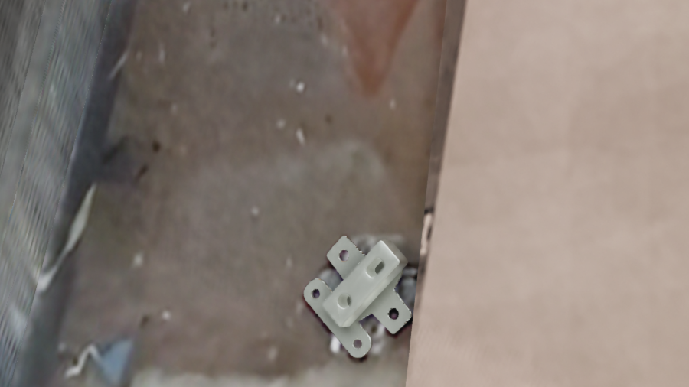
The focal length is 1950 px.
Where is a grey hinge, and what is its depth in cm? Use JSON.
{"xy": [341, 307], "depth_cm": 101.3}
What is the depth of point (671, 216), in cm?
90.0
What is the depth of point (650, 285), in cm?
90.2
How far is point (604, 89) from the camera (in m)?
0.922
